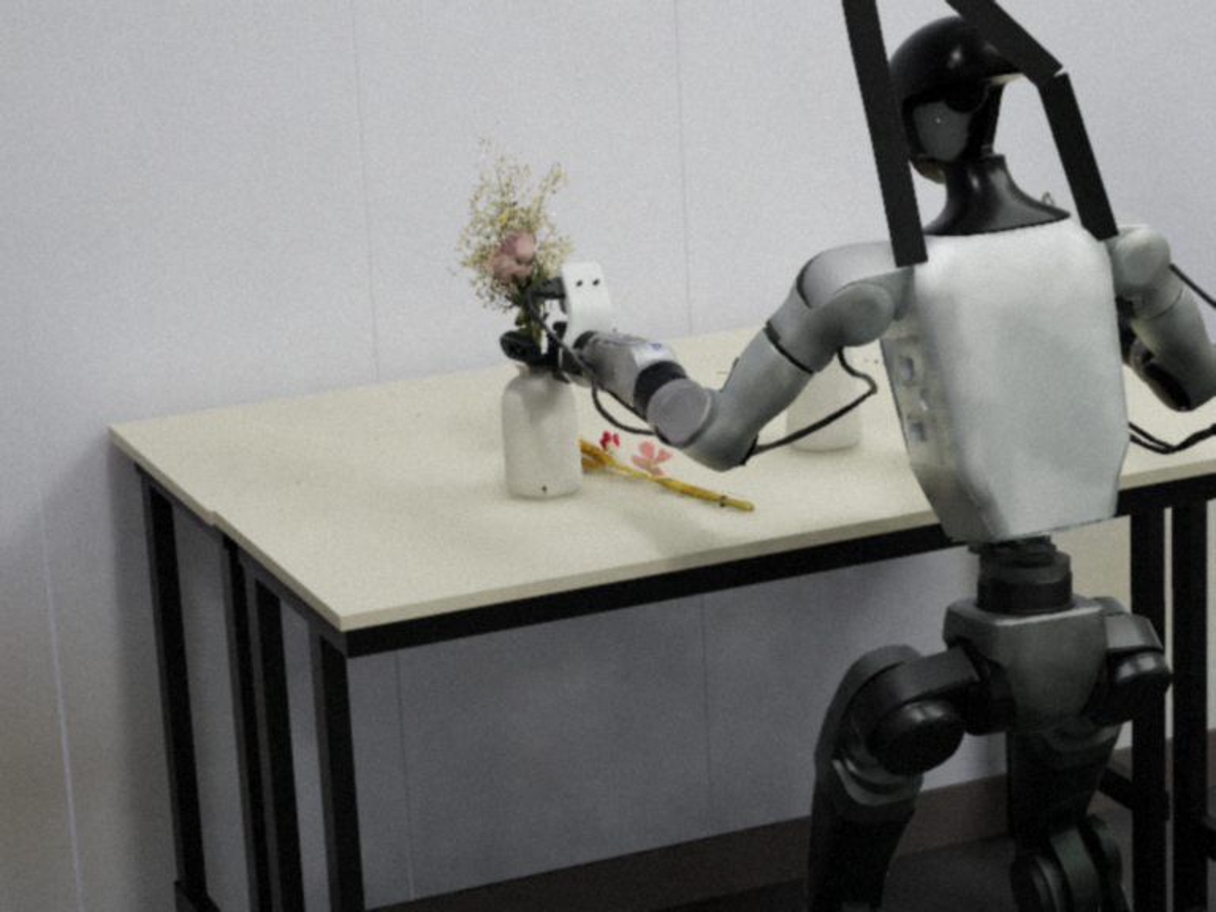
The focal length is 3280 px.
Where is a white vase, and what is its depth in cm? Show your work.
Position in the image: (524, 402)
Edge pixels: (502, 432), (577, 426)
Apparent size = sqrt((577 - 502)**2 + (432 - 426)**2) = 75 px
True size ~ 7.8 cm
Depth = focal length * true size / apparent size = 3280 * 7.8 / 75 = 341.1 cm
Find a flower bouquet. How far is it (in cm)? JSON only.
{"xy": [502, 258], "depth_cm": 333.8}
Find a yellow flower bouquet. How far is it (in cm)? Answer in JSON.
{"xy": [659, 478], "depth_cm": 338.3}
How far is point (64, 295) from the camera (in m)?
3.70
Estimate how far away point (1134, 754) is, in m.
4.01
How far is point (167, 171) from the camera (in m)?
3.71
